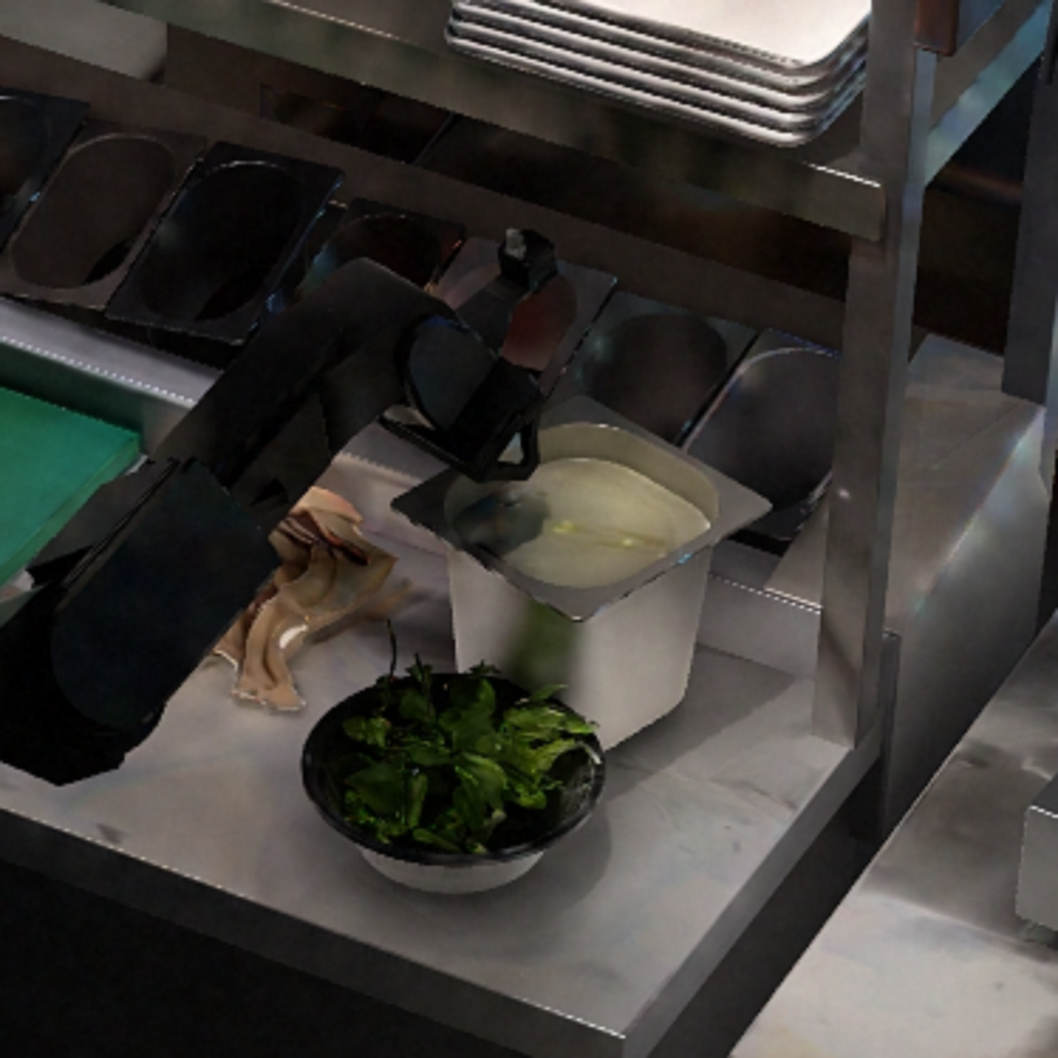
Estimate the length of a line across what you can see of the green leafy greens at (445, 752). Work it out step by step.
Physical size ≈ 12.1 cm
Opposite edges: (352, 718), (543, 789)
Size in the image = √((543 - 352)² + (789 - 718)²) = 204 px
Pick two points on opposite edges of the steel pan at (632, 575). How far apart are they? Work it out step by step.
Physical size ≈ 18.5 cm
Opposite edges: (426, 481), (695, 628)
Size in the image = √((695 - 426)² + (628 - 481)²) = 307 px
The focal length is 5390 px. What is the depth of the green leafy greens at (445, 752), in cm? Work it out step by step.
Distance = focal length · physical size / size in the image = 5390 · 12.1 / 204 = 319.7 cm
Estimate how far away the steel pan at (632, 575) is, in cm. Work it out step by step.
Distance = focal length · physical size / size in the image = 5390 · 18.5 / 307 = 324.8 cm
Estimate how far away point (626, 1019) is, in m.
3.055
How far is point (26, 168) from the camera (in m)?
3.665
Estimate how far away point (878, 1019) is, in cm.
306.6
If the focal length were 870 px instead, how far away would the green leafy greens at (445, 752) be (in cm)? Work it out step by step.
Distance = focal length · physical size / size in the image = 870 · 12.1 / 204 = 51.6 cm
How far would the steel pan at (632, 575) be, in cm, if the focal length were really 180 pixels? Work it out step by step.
Distance = focal length · physical size / size in the image = 180 · 18.5 / 307 = 10.8 cm
